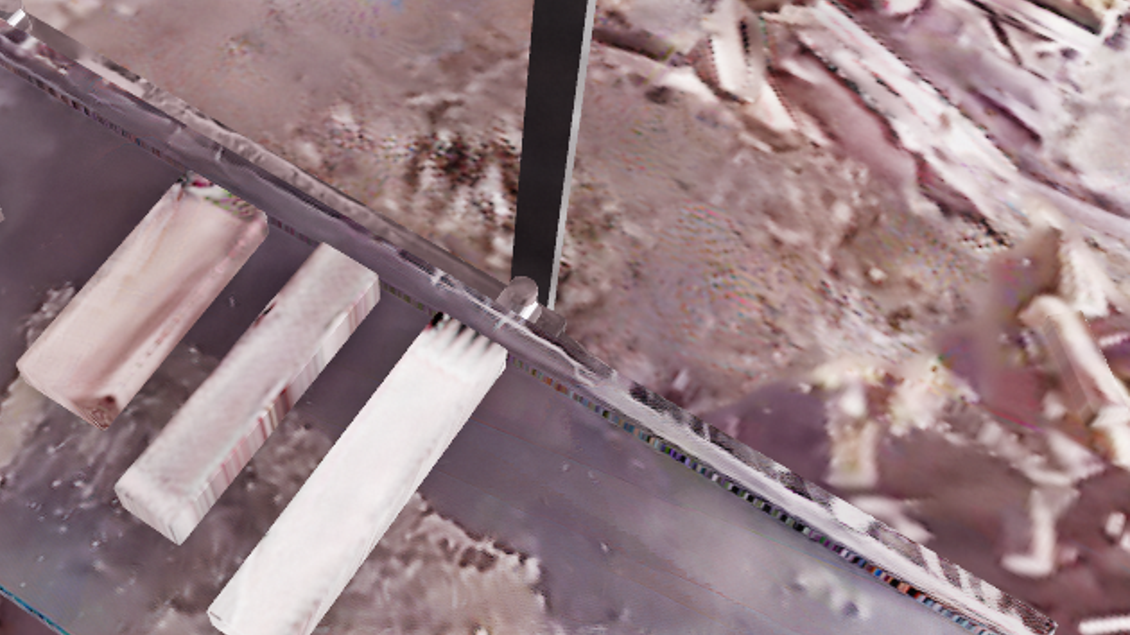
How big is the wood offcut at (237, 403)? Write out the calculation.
Real size ≈ 20.2 cm
Edge pixels: (143, 520), (354, 261)
Size in the image = √((354 − 143)² + (520 − 261)²) = 334 px
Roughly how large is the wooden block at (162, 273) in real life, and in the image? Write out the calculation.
Real size ≈ 17.1 cm
Edge pixels: (56, 401), (230, 193)
Size in the image = √((230 − 56)² + (401 − 193)²) = 271 px
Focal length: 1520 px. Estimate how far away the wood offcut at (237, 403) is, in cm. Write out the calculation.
Depth = focal length × real size / size in the image = 1520 × 20.2 / 334 = 91.9 cm
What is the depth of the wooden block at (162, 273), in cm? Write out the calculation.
Depth = focal length × real size / size in the image = 1520 × 17.1 / 271 = 95.9 cm
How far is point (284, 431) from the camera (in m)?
0.912
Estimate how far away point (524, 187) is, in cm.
139.5
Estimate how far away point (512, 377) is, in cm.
92.9
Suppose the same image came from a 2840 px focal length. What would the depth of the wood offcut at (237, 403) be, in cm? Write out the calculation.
Depth = focal length × real size / size in the image = 2840 × 20.2 / 334 = 171.8 cm
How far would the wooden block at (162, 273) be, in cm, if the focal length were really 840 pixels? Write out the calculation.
Depth = focal length × real size / size in the image = 840 × 17.1 / 271 = 53.0 cm
